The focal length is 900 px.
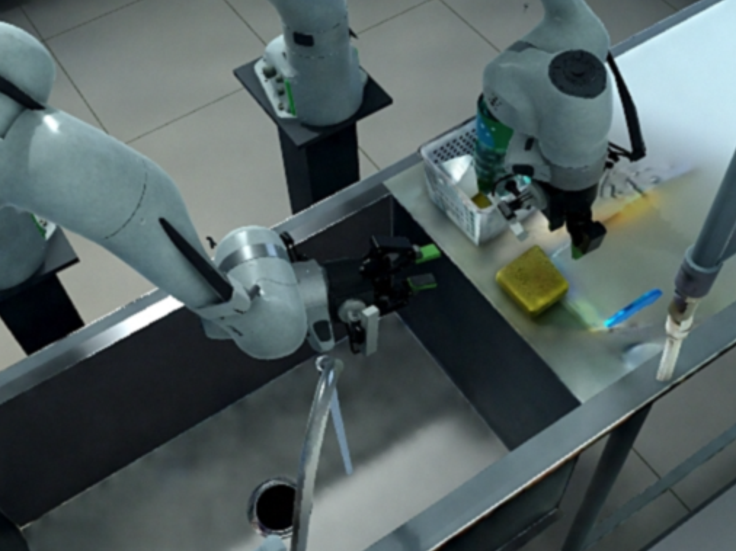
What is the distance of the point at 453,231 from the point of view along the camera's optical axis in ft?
4.782

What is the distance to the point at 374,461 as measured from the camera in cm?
160.5

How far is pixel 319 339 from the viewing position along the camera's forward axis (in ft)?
4.087

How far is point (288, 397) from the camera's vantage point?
1.685 meters

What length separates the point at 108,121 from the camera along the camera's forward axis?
2.900m

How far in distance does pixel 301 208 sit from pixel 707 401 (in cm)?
115.0

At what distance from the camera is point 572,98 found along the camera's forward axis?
3.431ft

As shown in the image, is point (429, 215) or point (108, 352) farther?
point (429, 215)

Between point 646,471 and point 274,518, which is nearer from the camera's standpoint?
point 274,518

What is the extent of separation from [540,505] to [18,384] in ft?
2.737

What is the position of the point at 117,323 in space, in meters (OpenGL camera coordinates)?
(-0.387, -0.074, -1.383)

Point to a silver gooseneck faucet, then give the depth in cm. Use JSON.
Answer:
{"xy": [322, 399], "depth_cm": 92.2}

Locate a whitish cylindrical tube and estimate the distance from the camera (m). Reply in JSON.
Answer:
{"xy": [671, 352], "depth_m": 1.058}

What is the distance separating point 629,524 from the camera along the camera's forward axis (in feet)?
6.821

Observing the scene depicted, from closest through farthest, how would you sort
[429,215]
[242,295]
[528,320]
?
[242,295]
[528,320]
[429,215]

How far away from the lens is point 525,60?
110.7 cm

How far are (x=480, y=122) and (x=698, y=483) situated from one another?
1218 mm

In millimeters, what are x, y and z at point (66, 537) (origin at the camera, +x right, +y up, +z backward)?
(-522, -453, -1550)

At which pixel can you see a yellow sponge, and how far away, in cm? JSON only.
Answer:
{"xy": [524, 274], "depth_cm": 137.8}

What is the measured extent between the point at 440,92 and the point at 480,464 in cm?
161.6
